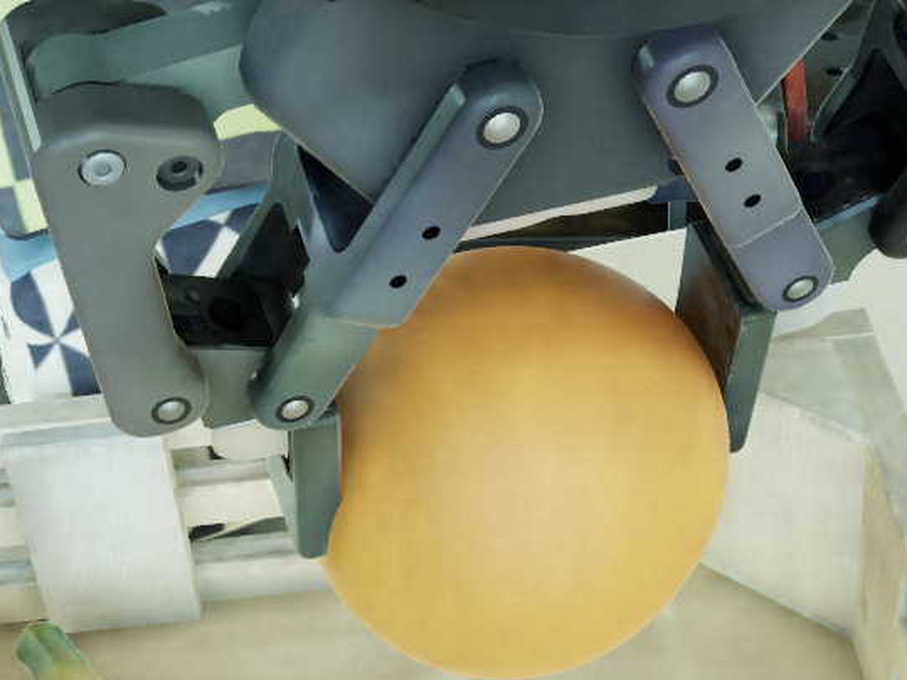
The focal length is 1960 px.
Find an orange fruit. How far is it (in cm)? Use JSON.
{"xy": [472, 458], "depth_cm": 29.4}
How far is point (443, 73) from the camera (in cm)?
24.4
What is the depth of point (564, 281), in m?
0.30
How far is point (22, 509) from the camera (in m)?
0.39
